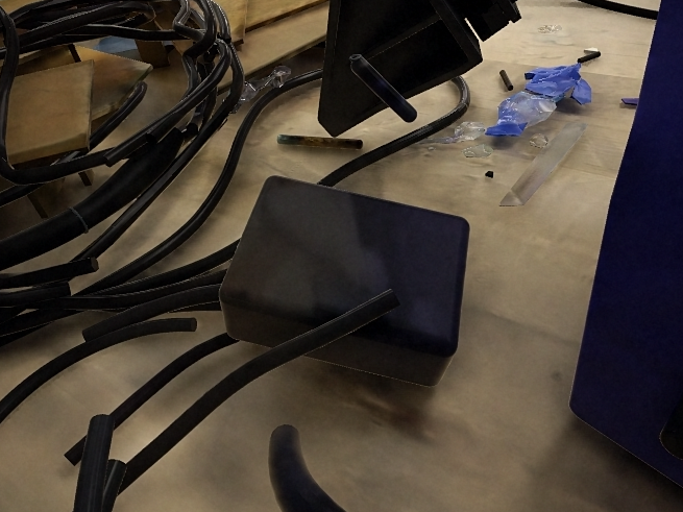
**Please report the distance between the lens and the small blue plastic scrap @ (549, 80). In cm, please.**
28.4

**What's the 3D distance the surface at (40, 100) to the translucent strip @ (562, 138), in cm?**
25.0

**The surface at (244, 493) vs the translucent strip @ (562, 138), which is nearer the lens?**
surface at (244, 493)

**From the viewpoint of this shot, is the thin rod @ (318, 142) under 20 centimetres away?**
no

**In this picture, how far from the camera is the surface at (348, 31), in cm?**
22.3

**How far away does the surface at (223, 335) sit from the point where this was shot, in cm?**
18.9

